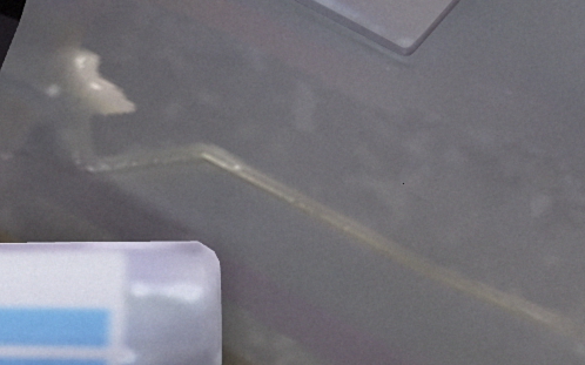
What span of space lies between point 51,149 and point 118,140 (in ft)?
0.034

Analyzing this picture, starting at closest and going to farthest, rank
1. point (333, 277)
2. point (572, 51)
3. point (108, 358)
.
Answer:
point (108, 358)
point (333, 277)
point (572, 51)

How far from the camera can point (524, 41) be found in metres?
0.533

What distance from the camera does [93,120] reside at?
50.8 cm

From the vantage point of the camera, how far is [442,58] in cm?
52.8

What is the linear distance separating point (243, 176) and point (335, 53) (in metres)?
0.032

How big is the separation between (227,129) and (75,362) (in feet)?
0.220

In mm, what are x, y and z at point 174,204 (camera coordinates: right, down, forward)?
(-18, 3, 499)

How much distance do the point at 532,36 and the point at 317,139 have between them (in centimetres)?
4.4

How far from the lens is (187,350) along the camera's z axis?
456mm

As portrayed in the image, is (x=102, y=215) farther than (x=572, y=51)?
No

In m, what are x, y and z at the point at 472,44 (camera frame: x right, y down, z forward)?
(0.029, -0.022, 0.531)

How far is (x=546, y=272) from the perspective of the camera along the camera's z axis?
0.499 metres

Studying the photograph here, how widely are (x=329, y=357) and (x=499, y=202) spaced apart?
0.137ft

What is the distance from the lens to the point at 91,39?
0.519 meters

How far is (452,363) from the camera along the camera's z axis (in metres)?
0.485

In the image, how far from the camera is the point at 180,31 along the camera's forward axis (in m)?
0.523

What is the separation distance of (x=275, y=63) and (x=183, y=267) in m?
0.070

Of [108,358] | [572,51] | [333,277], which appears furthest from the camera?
[572,51]

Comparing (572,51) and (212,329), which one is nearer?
(212,329)

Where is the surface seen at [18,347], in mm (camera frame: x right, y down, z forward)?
(-37, 23, 454)

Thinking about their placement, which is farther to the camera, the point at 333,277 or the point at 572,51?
the point at 572,51

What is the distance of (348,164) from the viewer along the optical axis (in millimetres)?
509
